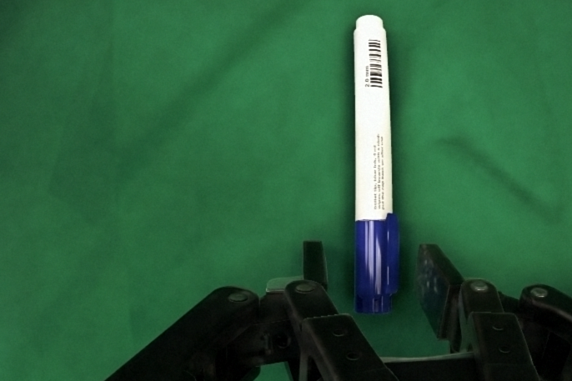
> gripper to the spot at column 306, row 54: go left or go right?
Left.
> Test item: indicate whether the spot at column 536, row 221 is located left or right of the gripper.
Right.
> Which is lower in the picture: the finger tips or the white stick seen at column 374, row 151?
The finger tips.
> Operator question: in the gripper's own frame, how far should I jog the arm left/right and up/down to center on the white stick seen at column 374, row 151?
3 millimetres to the right, then 41 millimetres up.
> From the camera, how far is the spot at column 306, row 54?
199 millimetres.
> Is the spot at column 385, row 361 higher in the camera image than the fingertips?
No.
